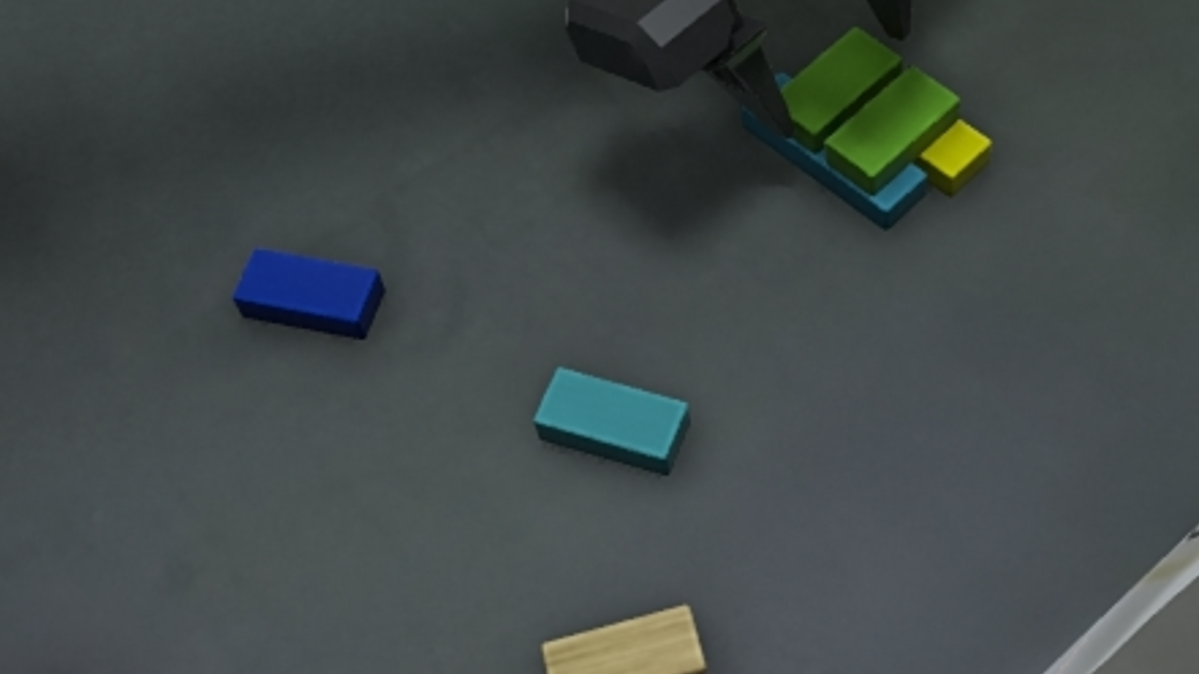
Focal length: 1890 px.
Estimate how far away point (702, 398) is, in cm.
75.3
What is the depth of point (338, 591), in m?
0.716
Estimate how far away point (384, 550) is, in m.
0.724
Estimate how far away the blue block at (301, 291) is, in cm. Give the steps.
Actual size ≈ 5.9 cm
Edge pixels: (239, 280), (380, 307)
Size in pixels = √((380 − 239)² + (307 − 280)²) = 144 px
Depth = focal length × actual size / size in pixels = 1890 × 5.9 / 144 = 77.4 cm
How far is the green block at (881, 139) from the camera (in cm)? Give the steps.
Actual size ≈ 5.6 cm
Edge pixels: (842, 174), (940, 87)
Size in pixels = √((940 − 842)² + (174 − 87)²) = 131 px
Depth = focal length × actual size / size in pixels = 1890 × 5.6 / 131 = 80.8 cm
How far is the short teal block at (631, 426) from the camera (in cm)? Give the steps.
Actual size ≈ 5.8 cm
Edge pixels: (541, 400), (682, 441)
Size in pixels = √((682 − 541)² + (441 − 400)²) = 147 px
Depth = focal length × actual size / size in pixels = 1890 × 5.8 / 147 = 74.6 cm
